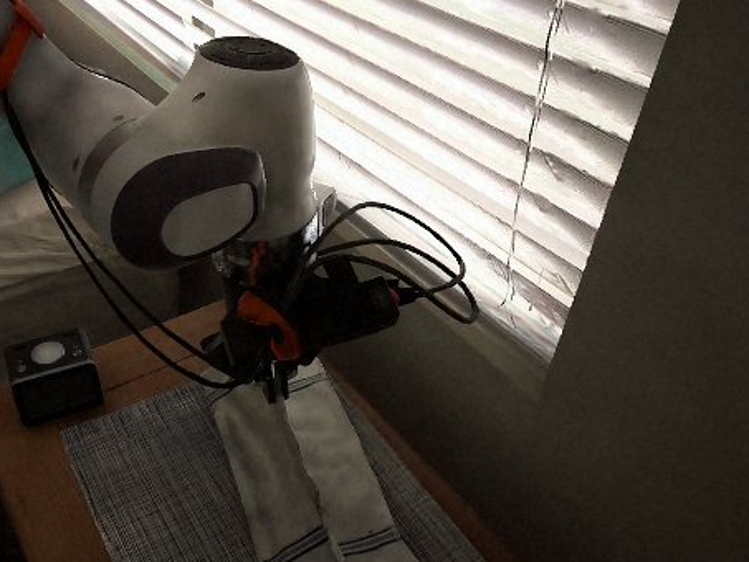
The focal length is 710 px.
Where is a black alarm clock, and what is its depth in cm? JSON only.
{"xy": [71, 389], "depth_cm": 83.8}
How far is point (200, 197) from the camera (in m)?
0.443
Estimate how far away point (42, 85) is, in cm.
47.7
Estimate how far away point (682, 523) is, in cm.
62.2
